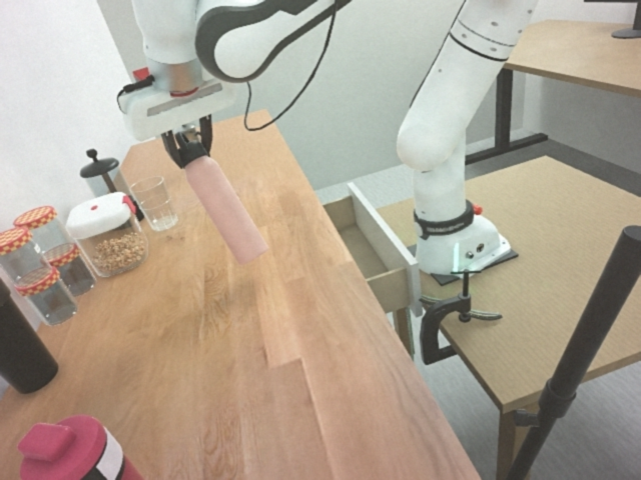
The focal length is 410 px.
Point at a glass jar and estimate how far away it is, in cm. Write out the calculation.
Position in the image: (31, 259)
Edge pixels: (15, 250), (36, 283)
Size in the image = √((36 - 15)² + (283 - 250)²) = 39 px
Actual size ≈ 7.5 cm
Distance = focal length × actual size / size in the image = 410 × 7.5 / 39 = 78.8 cm
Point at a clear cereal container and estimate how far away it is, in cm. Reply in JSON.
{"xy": [99, 241], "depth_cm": 91.8}
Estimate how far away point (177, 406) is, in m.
0.62
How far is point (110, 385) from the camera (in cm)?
68.0
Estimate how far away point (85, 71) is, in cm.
159.8
